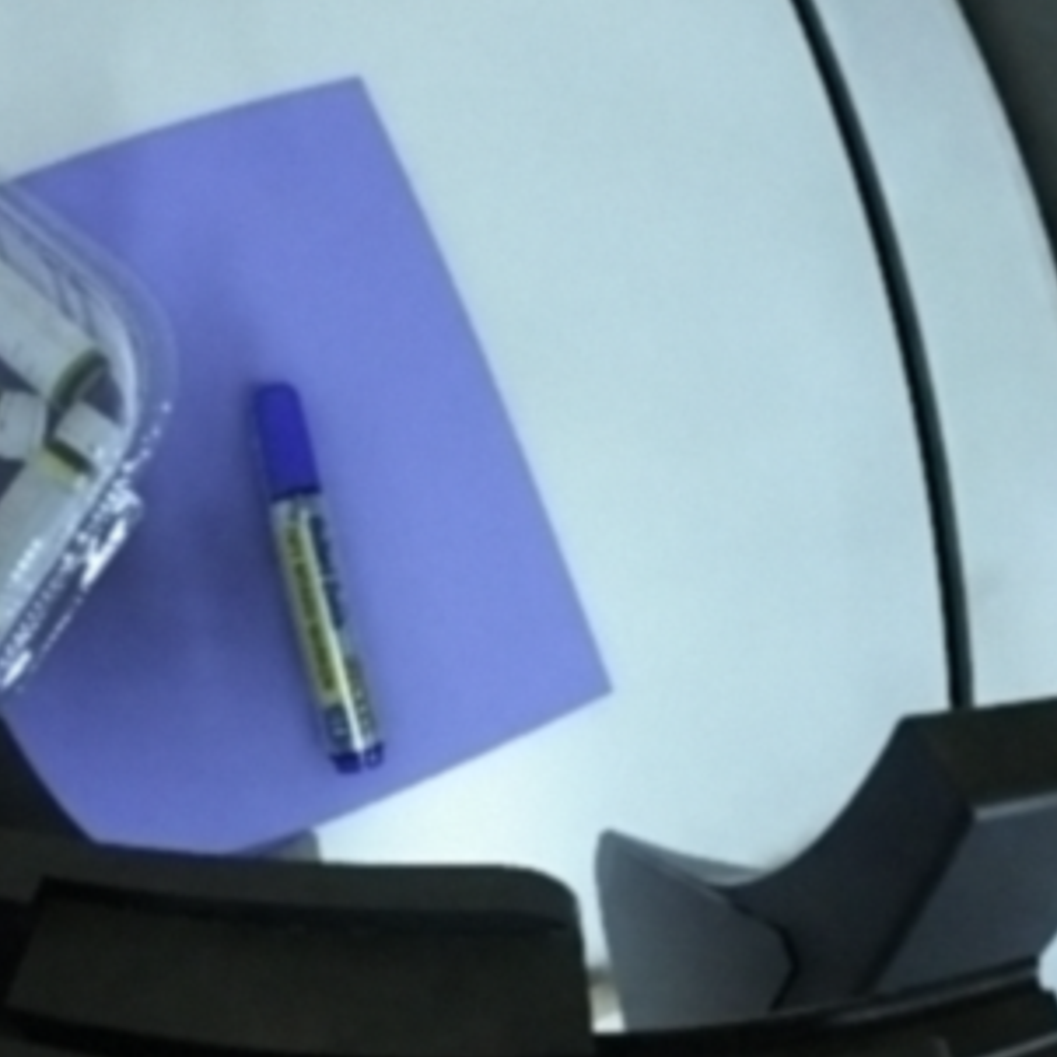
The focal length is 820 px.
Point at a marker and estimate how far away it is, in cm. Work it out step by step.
Location: (348, 670)
Endpoints: (292, 490), (361, 773)
Size in the image = sqrt((361 - 292)**2 + (773 - 490)**2) = 291 px
Actual size ~ 9.3 cm
Depth = focal length * actual size / size in the image = 820 * 9.3 / 291 = 26.2 cm
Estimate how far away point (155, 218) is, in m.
0.274
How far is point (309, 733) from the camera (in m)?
0.267
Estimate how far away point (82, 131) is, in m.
0.272
